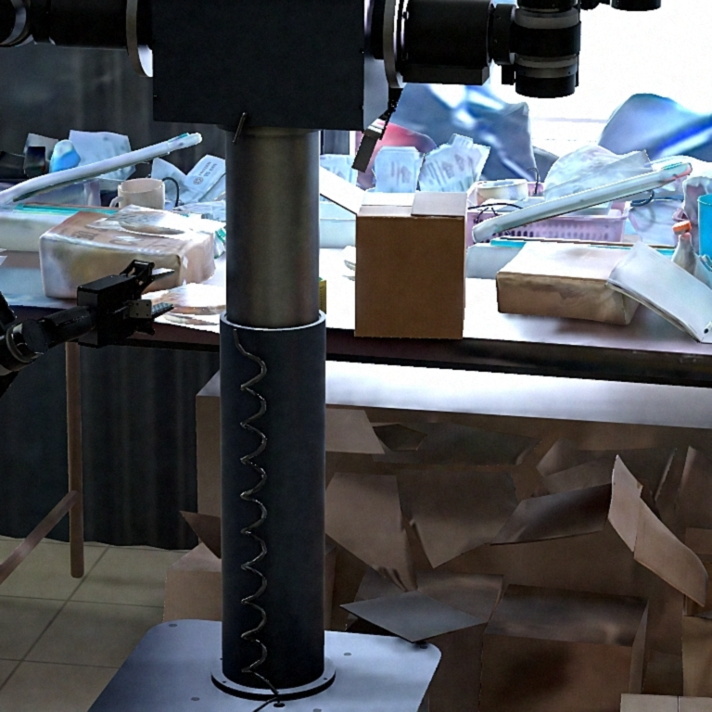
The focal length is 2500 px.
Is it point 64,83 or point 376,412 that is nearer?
point 376,412

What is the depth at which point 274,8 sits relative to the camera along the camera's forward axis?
136.06 inches

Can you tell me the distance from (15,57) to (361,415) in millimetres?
1175

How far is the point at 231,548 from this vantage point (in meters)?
3.72

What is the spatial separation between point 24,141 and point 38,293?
814mm

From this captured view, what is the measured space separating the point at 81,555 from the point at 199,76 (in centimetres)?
168.8

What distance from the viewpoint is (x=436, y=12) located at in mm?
3466

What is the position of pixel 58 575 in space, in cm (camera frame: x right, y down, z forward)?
(-59.4, 43.8, 499.4)

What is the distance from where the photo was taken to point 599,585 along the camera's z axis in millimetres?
4404

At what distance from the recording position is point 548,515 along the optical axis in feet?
13.14

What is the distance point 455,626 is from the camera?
3985mm

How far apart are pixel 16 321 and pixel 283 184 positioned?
47.5 centimetres

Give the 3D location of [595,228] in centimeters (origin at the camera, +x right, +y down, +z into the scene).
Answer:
(42.5, -22.6, 442.7)

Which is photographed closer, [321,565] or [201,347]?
[321,565]

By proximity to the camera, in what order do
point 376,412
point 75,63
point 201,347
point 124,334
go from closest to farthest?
1. point 124,334
2. point 201,347
3. point 376,412
4. point 75,63

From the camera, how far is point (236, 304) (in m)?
3.62

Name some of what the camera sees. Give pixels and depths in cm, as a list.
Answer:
- clear plastic pouch (140,223): 430.9 cm
- brown cardboard box (405,273): 394.8 cm

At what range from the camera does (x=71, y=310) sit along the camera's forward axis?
376.8 centimetres
